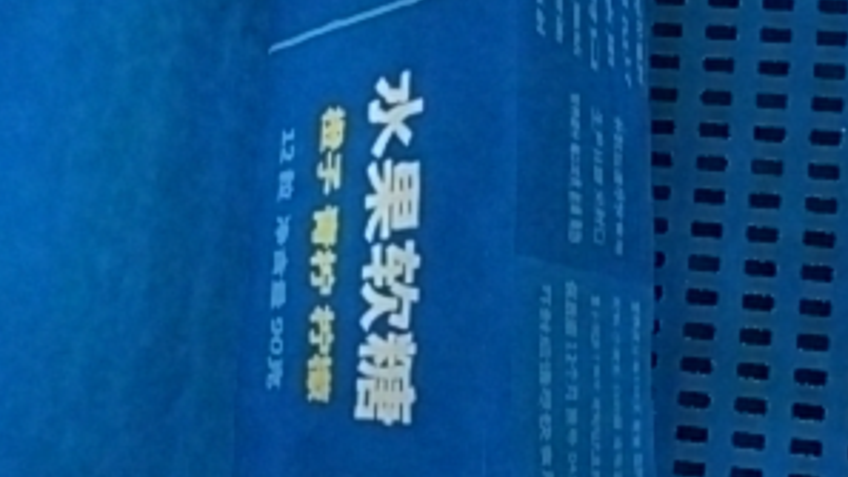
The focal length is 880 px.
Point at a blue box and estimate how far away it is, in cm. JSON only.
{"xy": [429, 198], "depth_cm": 13.5}
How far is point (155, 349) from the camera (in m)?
0.15
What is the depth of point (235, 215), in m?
0.17
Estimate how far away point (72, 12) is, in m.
0.13
